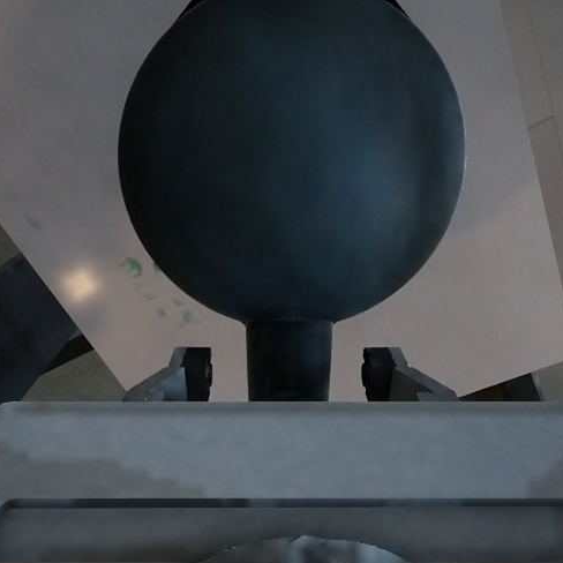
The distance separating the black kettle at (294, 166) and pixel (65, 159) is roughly 28 centimetres.
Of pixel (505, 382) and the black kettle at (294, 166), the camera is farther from pixel (505, 382).
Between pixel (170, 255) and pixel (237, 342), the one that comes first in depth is pixel (170, 255).
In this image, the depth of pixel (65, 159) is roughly 35 centimetres.
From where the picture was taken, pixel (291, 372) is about 17 centimetres away.
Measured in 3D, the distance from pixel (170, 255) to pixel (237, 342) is 27 centimetres.
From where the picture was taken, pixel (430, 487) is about 11 centimetres away.
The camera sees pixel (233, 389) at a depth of 44 centimetres.
